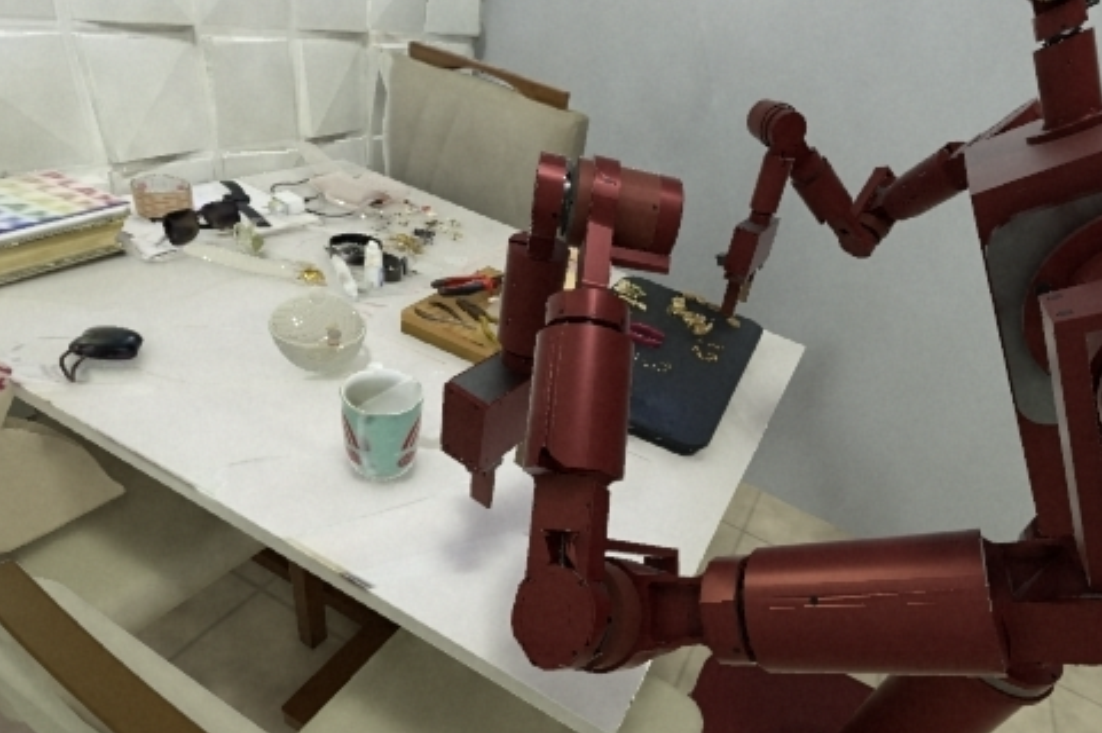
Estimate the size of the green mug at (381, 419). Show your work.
True span ≈ 12.6 cm
Edge pixels: (381, 364), (381, 478)
Span in the image = 478 - 364 = 114 px
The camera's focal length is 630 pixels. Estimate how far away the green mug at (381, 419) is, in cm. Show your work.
Depth = focal length · true span / span in the image = 630 · 12.6 / 114 = 69.6 cm
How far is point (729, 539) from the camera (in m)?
1.852
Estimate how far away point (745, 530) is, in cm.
189.9
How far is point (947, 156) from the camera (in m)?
0.929
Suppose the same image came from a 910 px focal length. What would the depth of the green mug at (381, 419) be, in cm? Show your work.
Depth = focal length · true span / span in the image = 910 · 12.6 / 114 = 100.6 cm
